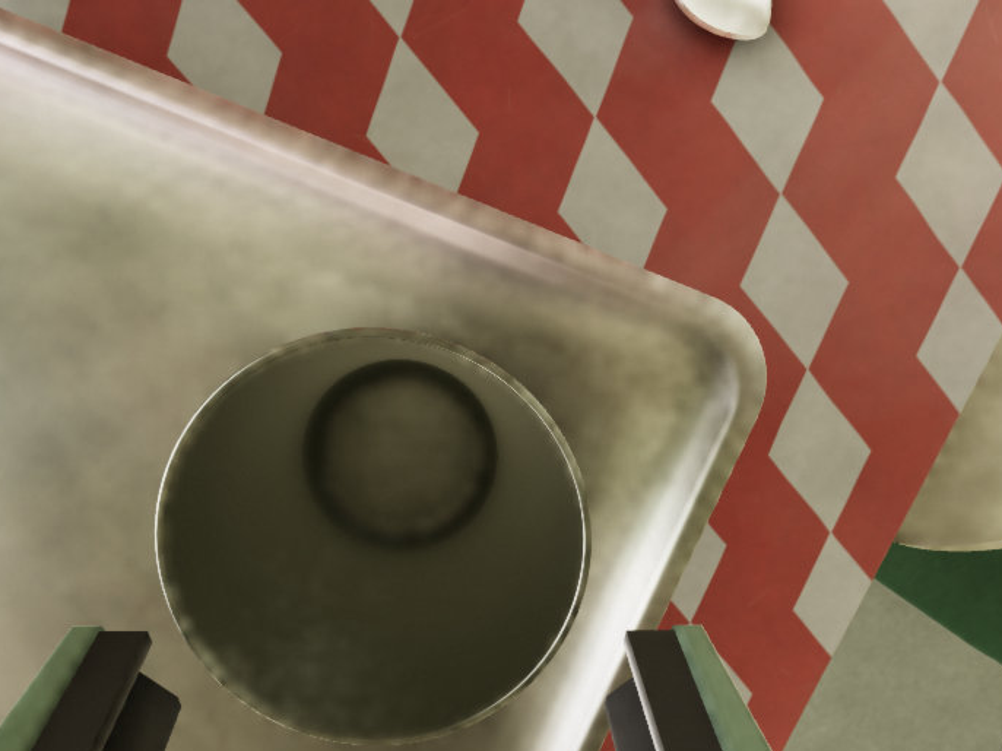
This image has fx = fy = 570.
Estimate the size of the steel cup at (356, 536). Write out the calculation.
Real size ≈ 6.8 cm
Endpoints: (154, 536), (591, 536)
Apparent size = 591 - 154 = 437 px
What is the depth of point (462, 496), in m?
0.161
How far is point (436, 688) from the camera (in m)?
0.103
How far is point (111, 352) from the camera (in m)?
0.158
